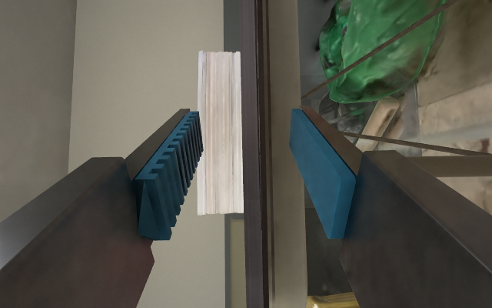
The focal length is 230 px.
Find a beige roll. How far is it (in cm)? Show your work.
Location: (386, 105)
Edges: (372, 112), (389, 122)
Size in the image = √((389 - 372)² + (122 - 112)²) = 20 px
Real size ≈ 9.5 cm
Distance = focal length × real size / size in the image = 230 × 9.5 / 20 = 109.2 cm
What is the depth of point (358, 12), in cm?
89.7
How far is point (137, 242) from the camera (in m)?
0.04
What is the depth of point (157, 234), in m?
0.05
